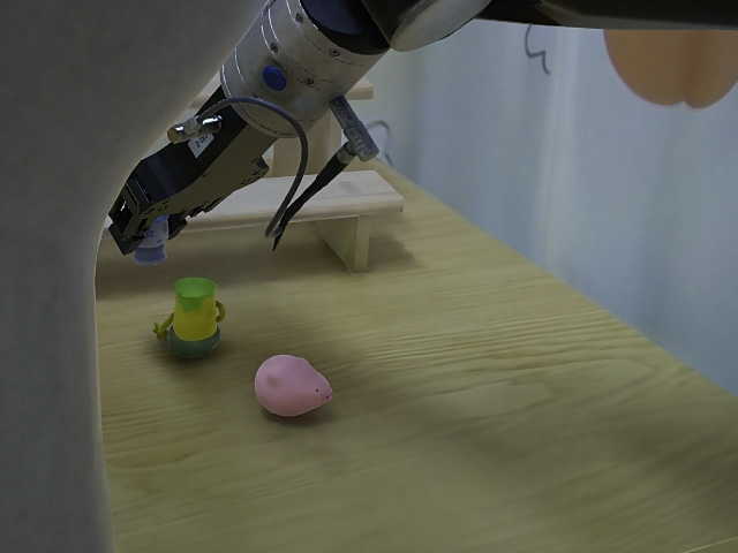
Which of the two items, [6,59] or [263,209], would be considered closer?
[6,59]

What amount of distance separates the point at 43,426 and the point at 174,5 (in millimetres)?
103

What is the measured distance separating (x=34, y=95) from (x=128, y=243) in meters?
0.495

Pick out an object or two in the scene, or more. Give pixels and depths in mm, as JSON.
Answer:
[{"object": "pink figurine", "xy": [299, 384], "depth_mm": 735}]

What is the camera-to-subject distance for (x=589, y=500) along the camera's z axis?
688mm

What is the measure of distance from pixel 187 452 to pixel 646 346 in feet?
0.997

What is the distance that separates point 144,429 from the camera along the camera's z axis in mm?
734

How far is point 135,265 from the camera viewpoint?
0.933 metres

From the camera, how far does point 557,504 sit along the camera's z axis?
684 millimetres

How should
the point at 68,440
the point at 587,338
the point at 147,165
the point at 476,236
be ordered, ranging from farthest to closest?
the point at 476,236
the point at 587,338
the point at 147,165
the point at 68,440

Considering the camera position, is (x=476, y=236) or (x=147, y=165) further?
(x=476, y=236)

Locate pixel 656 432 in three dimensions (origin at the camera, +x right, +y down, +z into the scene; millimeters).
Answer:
(158, 86, 753)

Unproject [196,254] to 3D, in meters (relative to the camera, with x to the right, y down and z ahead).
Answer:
(-0.120, -0.016, 0.956)

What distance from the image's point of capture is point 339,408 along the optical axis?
0.763 m

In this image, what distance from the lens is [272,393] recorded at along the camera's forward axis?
0.736 metres

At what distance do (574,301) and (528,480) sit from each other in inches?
9.12

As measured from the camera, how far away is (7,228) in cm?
29.4

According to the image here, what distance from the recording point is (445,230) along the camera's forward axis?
101.5 cm
